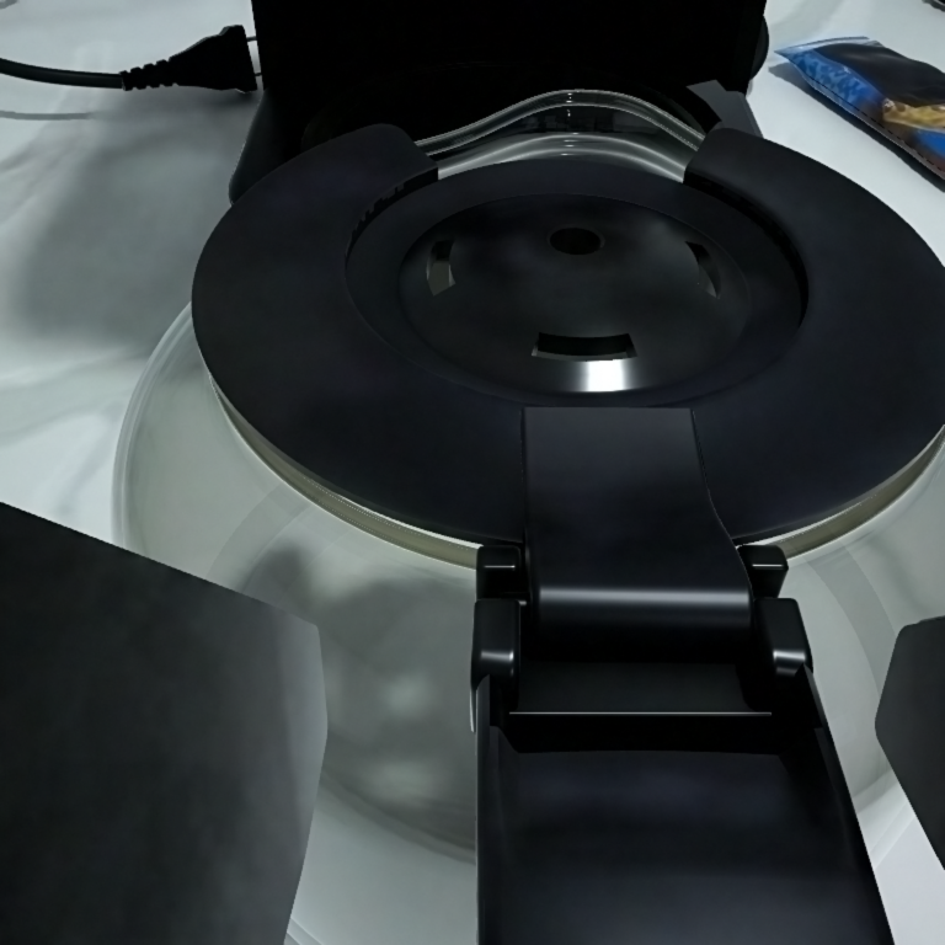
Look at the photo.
Q: Say whether the point at 825,289 is less than 4 centimeters from the pincer tips. Format: JSON
A: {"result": false}
Q: How far away along the pointing direction is the black power cord from the gripper fingertips (centimetres)? Format: JSON
A: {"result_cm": 33.6}
Q: How far ahead of the fingertips is the blue packet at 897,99, measured along the gripper's pointing direction (centimetres)? Format: JSON
A: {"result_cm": 31.7}
Q: The gripper must shift which way to line up with the blue packet, left or right? Format: JSON
A: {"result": "right"}
Q: how much sideways and how much vertical for the gripper to target the black power cord
I need it in centimetres. Format: JSON Use signs: + is left and down.
A: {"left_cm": 10.5, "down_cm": -1.3}
Q: How far are the gripper fingertips from the point at 409,149 (centimetres)? Format: JSON
A: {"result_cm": 8.8}
Q: how far left-right is the point at 83,262 relative to the hand
I need it in centimetres. Format: JSON Positive means left.
A: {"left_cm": 13.1}
